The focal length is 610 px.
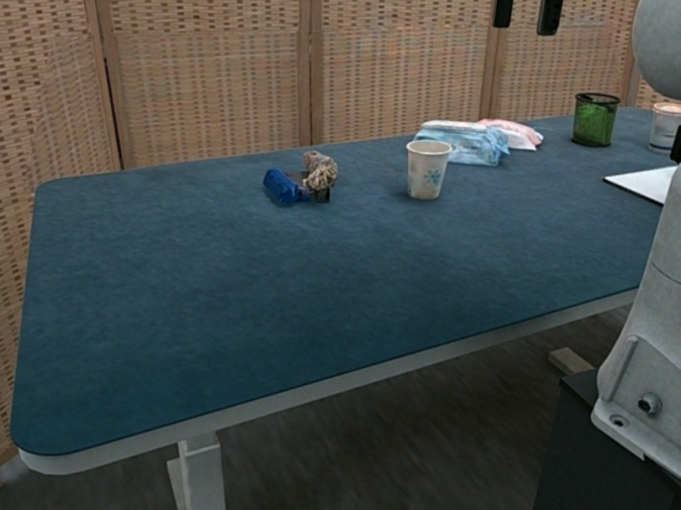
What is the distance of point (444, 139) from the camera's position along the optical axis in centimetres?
119.9

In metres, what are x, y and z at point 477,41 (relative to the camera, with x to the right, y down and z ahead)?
(0.362, -0.563, 1.604)

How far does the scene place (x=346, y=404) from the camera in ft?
5.35

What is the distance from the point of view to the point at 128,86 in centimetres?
140.0

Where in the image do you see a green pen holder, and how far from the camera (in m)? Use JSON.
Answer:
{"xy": [592, 131], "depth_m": 1.298}

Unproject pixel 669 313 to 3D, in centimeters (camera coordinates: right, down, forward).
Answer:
(26.6, 4.7, 49.3)

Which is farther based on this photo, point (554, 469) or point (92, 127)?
point (92, 127)

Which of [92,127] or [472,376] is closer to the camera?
[92,127]

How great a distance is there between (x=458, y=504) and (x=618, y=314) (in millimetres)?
1058

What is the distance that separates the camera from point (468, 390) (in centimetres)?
169.4

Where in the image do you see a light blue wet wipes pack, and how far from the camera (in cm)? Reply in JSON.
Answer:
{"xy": [463, 143], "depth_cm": 118.9}

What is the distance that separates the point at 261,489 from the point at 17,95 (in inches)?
38.13

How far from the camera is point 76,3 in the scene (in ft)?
4.14

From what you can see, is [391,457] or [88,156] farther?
[391,457]

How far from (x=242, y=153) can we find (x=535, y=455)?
1055mm

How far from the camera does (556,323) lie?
2.387 feet

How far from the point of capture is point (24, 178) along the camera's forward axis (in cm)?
124.0

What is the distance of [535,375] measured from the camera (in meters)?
1.76

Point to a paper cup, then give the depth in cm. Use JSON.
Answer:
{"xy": [429, 160], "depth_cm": 97.3}

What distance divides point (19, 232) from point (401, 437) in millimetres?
994
